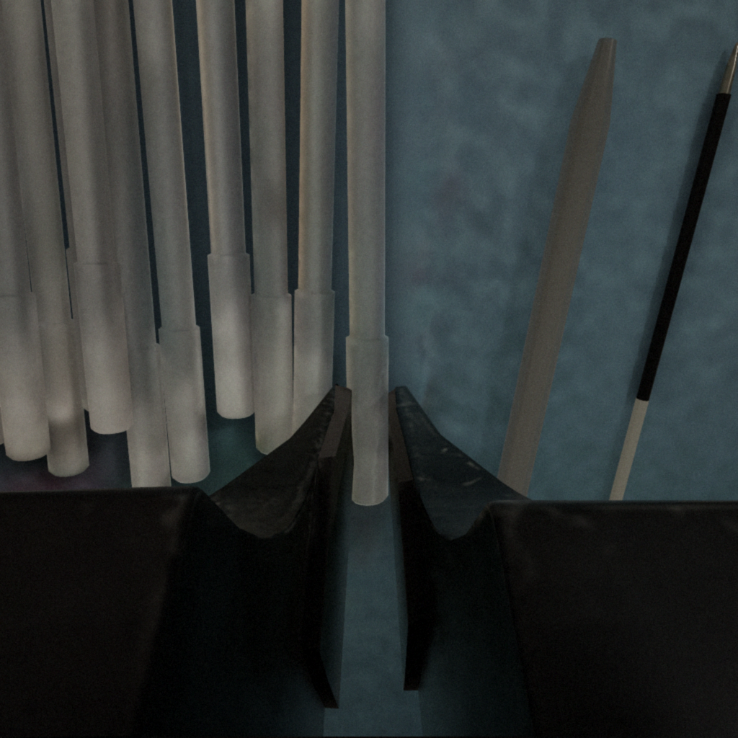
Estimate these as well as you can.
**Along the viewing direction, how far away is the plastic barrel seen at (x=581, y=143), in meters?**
roughly 0.136 m

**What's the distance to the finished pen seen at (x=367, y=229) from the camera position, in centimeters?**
roughly 13.2 cm

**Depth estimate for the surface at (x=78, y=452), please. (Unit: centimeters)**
roughly 16.1 cm

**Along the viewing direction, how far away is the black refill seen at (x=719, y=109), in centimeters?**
roughly 13.9 cm

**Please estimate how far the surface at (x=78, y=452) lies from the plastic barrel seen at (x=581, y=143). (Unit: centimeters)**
roughly 14.9 cm

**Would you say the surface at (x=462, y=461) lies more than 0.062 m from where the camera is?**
yes

